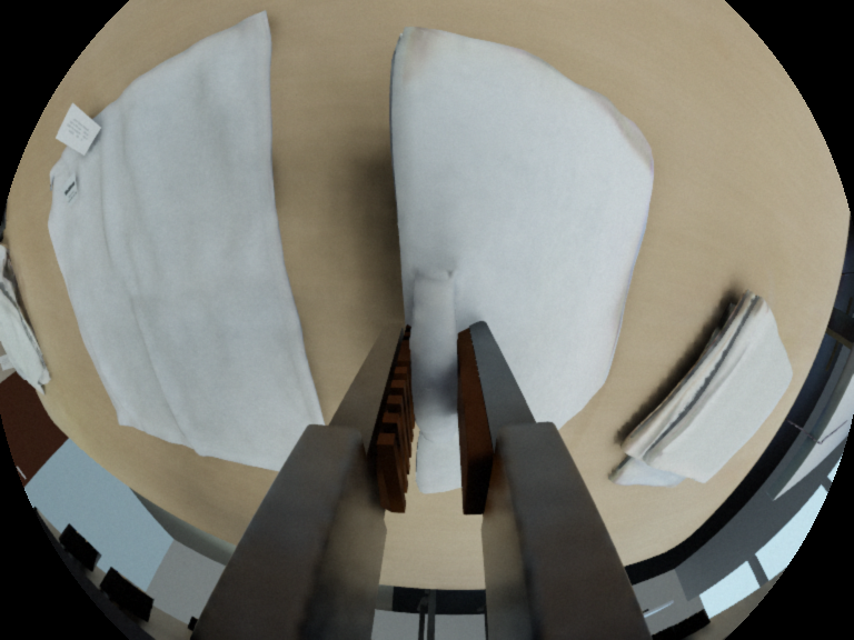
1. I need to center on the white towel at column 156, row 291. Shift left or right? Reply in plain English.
Easy: left.
